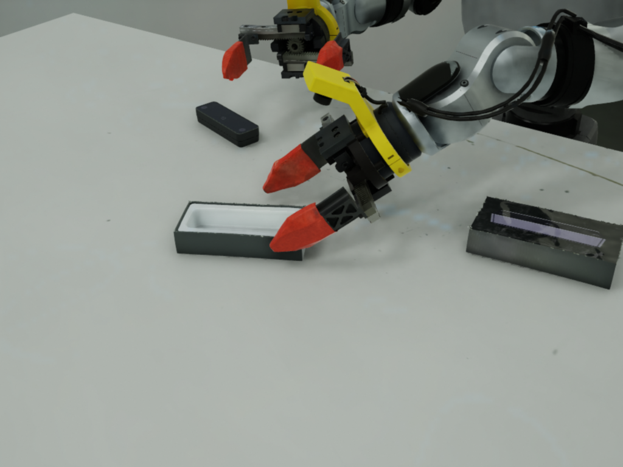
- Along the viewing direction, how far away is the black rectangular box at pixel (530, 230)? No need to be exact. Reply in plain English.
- About 22 inches.
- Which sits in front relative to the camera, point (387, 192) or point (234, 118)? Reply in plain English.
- Point (387, 192) is closer to the camera.
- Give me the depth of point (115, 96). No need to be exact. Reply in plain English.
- Approximately 34 inches.
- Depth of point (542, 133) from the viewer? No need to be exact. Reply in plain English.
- Estimated at 30 inches.
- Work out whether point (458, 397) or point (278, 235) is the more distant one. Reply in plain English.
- Point (278, 235) is deeper.
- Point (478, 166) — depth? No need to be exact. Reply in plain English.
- Roughly 28 inches from the viewpoint.
